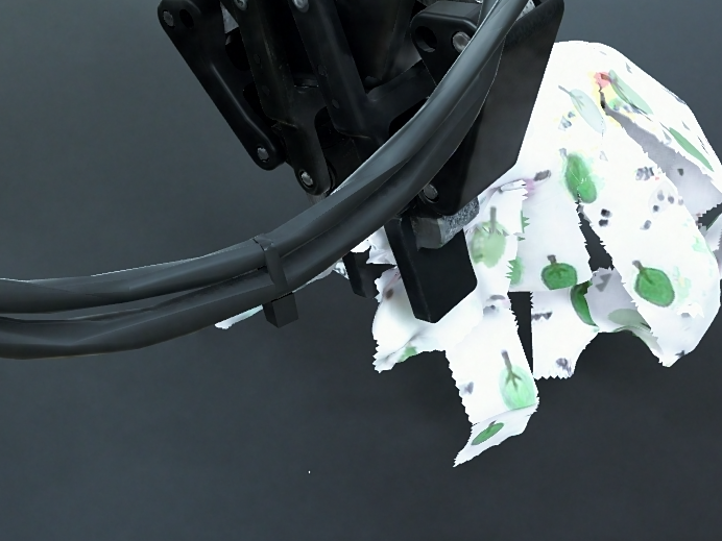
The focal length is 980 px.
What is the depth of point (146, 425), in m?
0.409
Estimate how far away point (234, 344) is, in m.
0.440
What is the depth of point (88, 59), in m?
0.602
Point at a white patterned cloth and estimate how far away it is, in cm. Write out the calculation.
Location: (638, 189)
Edge pixels: (465, 405), (690, 109)
Apparent span = √((690 − 465)² + (405 − 109)²) = 372 px
Real span ≈ 13.1 cm
Depth = focal length × real span ÷ apparent span = 980 × 13.1 ÷ 372 = 34.5 cm
